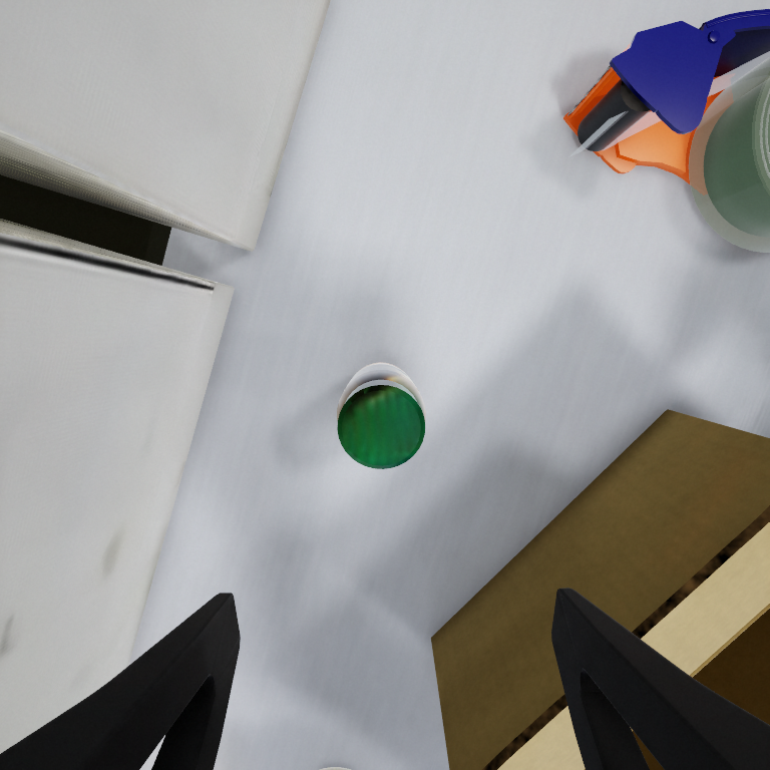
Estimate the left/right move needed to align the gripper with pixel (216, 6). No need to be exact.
Left 0.06 m.
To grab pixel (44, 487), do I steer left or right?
Left.
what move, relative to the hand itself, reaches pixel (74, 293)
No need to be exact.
Left 0.09 m / up 0.06 m / forward 0.06 m.
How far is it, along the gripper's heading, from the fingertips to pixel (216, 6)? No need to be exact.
0.11 m.
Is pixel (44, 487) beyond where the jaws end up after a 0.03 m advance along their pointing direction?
Yes.
